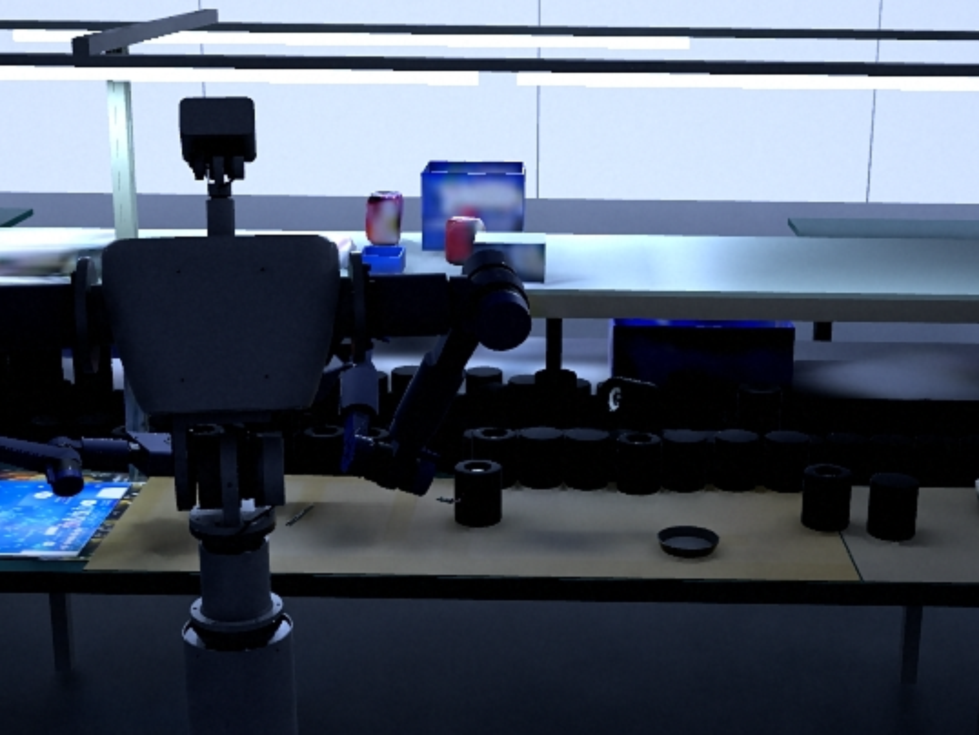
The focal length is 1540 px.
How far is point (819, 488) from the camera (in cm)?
281.5
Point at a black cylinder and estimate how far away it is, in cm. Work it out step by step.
Position in the image: (676, 475)
Opposite edges: (682, 492), (685, 429)
Size in pixels = √((685 − 682)² + (492 − 429)²) = 63 px
Physical size ≈ 12.7 cm
Distance = focal length × physical size / size in pixels = 1540 × 12.7 / 63 = 310.4 cm
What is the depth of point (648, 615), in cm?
427.4
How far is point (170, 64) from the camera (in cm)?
266.3
